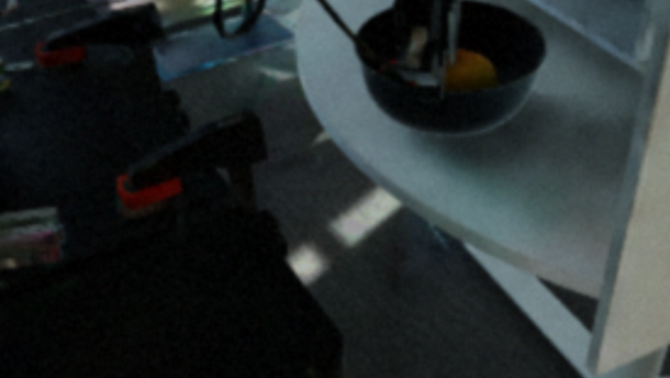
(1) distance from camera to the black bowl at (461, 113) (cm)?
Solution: 66.7 cm.
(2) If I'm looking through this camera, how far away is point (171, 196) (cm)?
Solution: 57.8 cm.
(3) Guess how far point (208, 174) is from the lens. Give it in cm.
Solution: 59.6 cm.
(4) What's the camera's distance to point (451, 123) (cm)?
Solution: 67.6 cm.
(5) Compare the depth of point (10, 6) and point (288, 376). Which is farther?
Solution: Point (10, 6).
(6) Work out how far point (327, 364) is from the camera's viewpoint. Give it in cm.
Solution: 45.2 cm.
